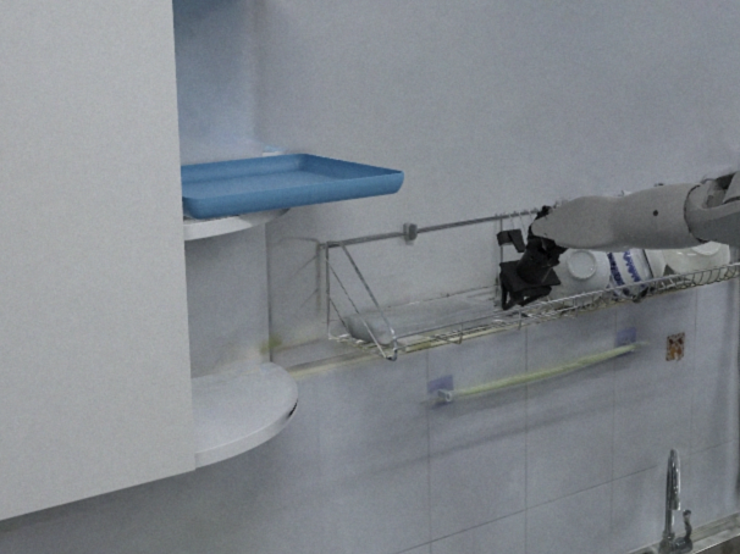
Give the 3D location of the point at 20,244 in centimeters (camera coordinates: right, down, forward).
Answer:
(-43.8, -4.1, 157.1)

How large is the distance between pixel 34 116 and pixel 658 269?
53.82 inches

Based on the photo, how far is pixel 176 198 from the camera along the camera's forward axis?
1.682 m

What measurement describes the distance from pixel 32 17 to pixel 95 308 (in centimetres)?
38.1

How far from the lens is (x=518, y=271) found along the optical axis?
2.285 m

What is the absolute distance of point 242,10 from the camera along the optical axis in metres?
2.054

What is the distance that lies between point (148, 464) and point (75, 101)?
20.02 inches

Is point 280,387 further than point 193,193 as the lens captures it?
Yes

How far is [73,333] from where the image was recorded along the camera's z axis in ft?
5.363

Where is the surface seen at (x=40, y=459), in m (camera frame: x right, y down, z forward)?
(-0.429, 0.238, 1.641)

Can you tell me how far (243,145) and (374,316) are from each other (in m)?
0.376

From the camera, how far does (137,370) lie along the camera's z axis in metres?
1.697

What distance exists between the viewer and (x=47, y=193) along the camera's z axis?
157.8cm

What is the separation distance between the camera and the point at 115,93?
160.5 centimetres

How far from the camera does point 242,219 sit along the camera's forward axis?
1.787m

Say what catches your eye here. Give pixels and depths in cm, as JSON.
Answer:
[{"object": "yellow towel rail", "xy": [446, 387], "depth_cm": 243.9}, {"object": "blue rectangular tray", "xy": [302, 172], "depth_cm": 213.3}, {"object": "wire dish rack", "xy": [408, 232], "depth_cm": 232.3}, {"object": "chrome tap spout", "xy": [669, 504], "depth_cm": 258.1}]

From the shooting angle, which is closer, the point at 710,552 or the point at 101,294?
the point at 101,294
